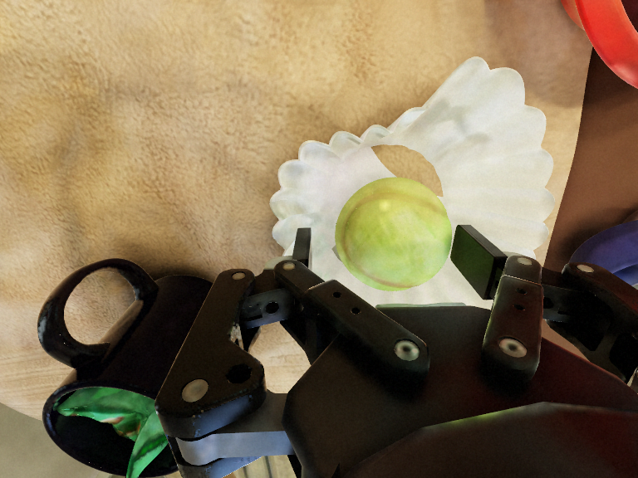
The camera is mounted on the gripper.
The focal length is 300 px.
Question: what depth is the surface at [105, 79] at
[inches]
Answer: 6.8 in

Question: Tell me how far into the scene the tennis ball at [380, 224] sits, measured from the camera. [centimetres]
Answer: 14.5 cm

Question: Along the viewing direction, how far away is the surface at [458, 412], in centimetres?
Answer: 6.5 cm

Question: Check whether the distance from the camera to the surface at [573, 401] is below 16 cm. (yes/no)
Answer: yes

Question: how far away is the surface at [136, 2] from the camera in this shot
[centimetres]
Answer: 15.7 cm

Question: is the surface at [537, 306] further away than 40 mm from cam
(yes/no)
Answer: yes

